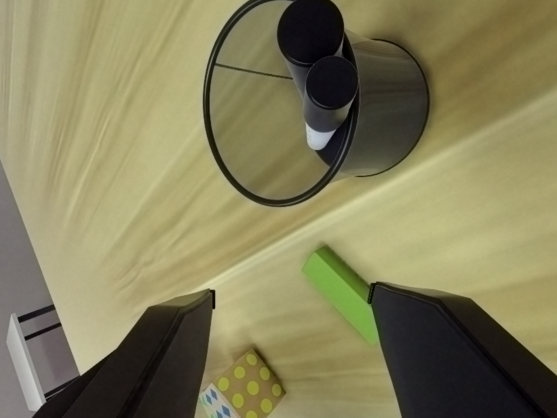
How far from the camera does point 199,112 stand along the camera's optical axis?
12.18 inches

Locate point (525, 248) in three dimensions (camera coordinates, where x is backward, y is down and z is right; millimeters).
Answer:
(-162, 20, 126)

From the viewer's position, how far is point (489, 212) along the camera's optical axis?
0.555 feet

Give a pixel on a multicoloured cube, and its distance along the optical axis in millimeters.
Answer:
(247, 401), 289 millimeters

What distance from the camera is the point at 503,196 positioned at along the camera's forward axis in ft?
0.537

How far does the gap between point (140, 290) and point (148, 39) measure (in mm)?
366

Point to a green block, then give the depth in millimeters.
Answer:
(358, 309), 219 millimeters

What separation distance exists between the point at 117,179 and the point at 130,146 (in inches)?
3.11

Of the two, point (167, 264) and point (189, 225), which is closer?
point (189, 225)

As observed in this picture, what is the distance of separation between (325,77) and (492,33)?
0.423 feet

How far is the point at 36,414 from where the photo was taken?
3.7 centimetres

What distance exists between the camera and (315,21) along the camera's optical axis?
8.5cm

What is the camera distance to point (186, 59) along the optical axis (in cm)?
30.5

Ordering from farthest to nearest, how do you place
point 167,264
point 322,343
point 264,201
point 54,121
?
point 54,121 > point 167,264 > point 322,343 > point 264,201

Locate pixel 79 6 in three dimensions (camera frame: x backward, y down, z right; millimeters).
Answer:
(-432, -284, -279)

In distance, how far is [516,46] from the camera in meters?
0.148

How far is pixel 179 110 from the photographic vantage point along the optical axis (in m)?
0.331

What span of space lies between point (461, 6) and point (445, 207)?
0.103 meters

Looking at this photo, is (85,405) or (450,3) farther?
(450,3)
